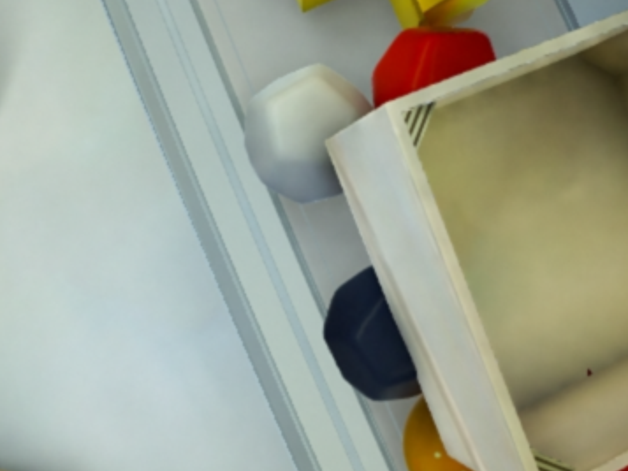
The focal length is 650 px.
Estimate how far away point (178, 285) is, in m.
0.305
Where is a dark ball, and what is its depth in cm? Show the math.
Position in the image: (370, 329)
Edge pixels: (341, 285), (389, 400)
Size in pixels = sqrt((389 - 341)^2 + (400 - 285)^2) = 125 px
True size ≈ 5.0 cm
Depth = focal length * true size / size in pixels = 650 * 5.0 / 125 = 26.0 cm
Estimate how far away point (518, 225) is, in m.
0.255
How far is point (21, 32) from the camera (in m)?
0.312
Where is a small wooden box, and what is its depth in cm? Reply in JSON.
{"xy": [613, 266], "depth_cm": 26.4}
